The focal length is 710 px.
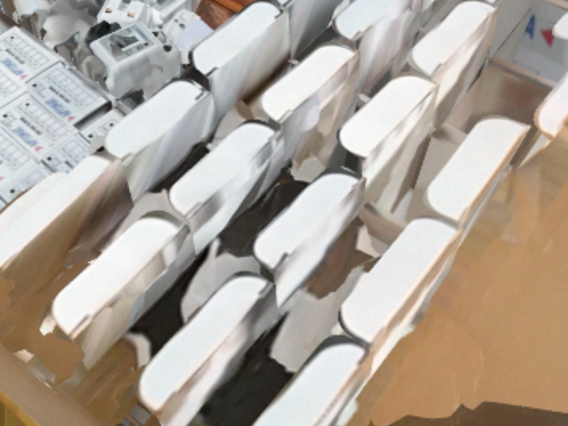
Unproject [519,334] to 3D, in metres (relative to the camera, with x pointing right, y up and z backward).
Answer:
(0.082, -0.042, -0.268)

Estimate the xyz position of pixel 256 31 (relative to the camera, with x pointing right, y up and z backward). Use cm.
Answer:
(-1.2, 7.9, -30.7)

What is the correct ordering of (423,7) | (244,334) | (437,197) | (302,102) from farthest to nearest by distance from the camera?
(423,7), (302,102), (437,197), (244,334)

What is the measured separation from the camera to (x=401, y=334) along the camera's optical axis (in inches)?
9.90

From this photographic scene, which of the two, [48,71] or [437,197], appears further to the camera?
[48,71]

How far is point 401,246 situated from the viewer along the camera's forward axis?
9.81 inches

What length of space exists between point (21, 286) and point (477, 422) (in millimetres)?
148

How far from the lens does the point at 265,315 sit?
243mm

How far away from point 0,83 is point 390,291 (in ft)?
1.16

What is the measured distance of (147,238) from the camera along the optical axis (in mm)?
243

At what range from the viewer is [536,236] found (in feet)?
0.95

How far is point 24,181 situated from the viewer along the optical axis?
435 mm

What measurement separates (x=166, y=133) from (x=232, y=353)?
0.09m

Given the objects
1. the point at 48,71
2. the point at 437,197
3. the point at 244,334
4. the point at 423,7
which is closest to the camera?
the point at 244,334

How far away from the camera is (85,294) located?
0.23 metres

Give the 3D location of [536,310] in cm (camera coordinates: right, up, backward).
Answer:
(9.0, -3.5, -27.3)

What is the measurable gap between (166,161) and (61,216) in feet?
0.20

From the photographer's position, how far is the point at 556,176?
0.994 feet

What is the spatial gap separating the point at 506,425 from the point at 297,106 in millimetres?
145

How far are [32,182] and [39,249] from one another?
214mm

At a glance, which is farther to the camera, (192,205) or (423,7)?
(423,7)

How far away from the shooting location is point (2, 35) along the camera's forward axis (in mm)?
508
